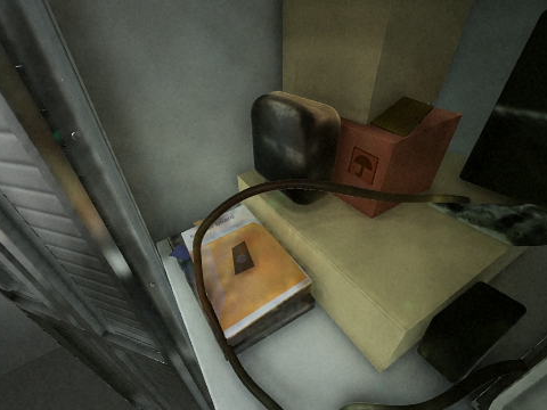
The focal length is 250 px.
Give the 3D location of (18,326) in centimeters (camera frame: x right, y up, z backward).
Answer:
(-107.3, -51.0, -91.9)

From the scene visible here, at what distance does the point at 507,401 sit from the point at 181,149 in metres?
0.27

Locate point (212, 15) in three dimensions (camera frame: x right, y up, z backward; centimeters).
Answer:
(-5.5, 16.5, -21.2)

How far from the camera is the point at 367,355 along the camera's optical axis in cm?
19.6

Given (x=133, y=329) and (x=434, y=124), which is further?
(x=133, y=329)

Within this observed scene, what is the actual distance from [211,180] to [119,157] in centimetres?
10.3

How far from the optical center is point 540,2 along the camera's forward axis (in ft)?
0.95

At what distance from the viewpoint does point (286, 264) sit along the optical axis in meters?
0.23

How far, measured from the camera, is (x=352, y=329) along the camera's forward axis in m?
0.20

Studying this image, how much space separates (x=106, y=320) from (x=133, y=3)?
1.410ft

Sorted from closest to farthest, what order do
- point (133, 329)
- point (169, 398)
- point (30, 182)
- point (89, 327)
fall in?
point (30, 182) → point (133, 329) → point (89, 327) → point (169, 398)

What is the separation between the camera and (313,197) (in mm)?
229

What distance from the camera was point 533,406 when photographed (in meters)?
0.10

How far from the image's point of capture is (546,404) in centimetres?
10.0

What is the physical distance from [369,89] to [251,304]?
18.9 centimetres

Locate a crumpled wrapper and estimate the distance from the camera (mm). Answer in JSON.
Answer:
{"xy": [512, 218], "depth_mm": 221}

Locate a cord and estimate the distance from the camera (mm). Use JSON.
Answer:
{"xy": [465, 341], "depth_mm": 166}

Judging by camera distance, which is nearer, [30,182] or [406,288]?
[406,288]

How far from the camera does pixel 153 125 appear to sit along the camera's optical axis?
0.23m

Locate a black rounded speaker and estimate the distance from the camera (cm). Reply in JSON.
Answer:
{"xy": [304, 131], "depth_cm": 19.2}
